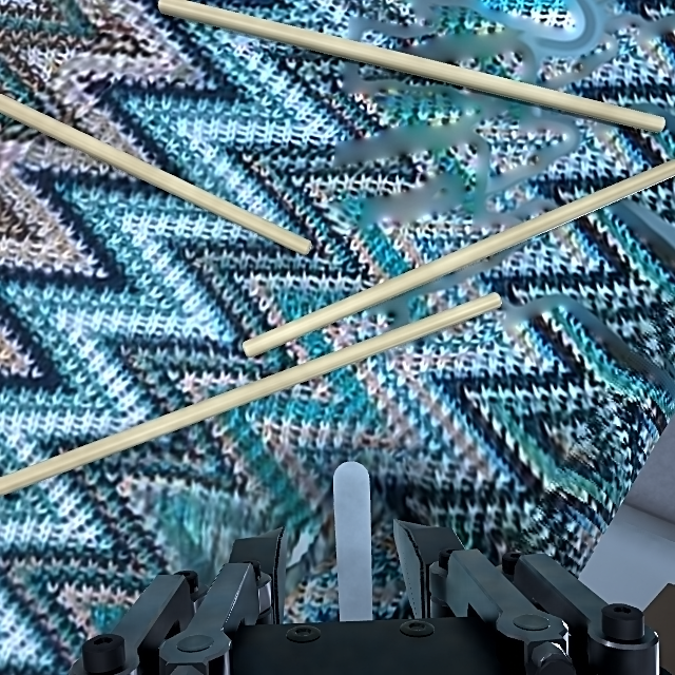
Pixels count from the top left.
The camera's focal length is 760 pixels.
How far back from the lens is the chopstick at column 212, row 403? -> roughly 0.266 m
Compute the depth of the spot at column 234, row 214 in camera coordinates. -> roughly 0.277 m
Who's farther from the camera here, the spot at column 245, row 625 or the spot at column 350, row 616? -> the spot at column 350, row 616
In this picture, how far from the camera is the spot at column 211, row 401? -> roughly 0.266 m
